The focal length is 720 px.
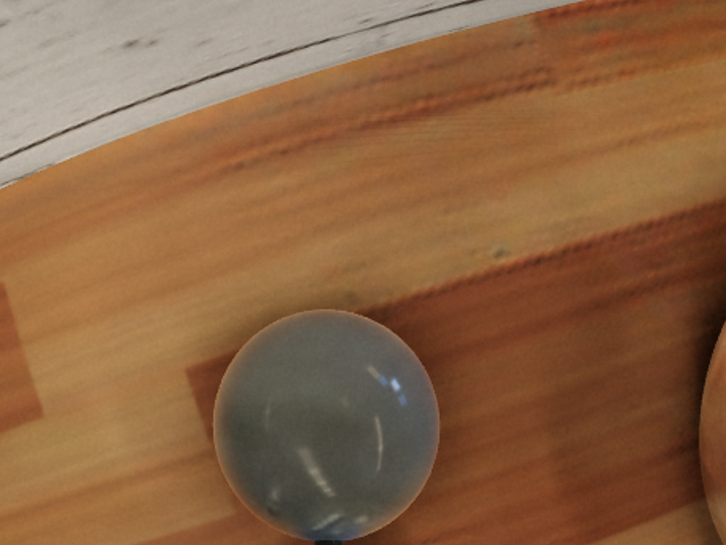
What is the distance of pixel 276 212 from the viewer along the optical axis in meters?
0.136

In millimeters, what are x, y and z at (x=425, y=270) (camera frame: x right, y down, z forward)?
(12, -1, 136)

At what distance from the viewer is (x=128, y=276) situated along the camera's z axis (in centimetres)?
13.5

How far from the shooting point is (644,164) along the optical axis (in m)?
0.140

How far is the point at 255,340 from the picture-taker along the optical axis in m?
0.111

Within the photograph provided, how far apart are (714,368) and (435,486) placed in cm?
6.0

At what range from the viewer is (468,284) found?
0.137 meters

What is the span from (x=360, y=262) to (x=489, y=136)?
0.035m

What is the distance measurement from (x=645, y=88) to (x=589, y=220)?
3.2 cm

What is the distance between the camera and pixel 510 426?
135 millimetres

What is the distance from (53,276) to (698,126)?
0.443 ft

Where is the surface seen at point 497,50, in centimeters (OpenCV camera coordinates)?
(2.7, -4.5, 14.0)

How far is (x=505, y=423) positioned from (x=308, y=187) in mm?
59

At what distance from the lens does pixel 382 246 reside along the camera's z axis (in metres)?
0.137

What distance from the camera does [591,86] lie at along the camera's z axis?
0.140 meters

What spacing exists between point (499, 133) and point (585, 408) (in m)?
0.056

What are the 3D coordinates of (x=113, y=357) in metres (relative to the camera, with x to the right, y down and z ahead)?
(-0.048, 0.016, 0.133)

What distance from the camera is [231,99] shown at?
0.138m
